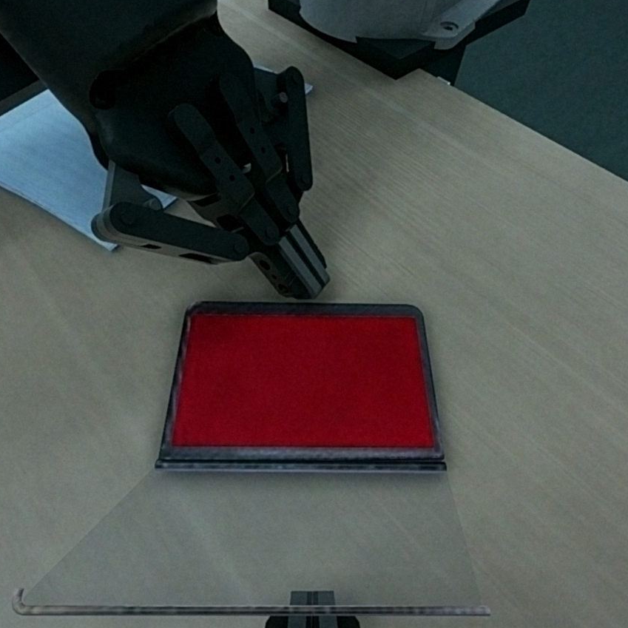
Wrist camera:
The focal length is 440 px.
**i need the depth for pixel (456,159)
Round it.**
31 cm

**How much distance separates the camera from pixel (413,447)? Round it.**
19 cm

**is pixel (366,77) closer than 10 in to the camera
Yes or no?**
no

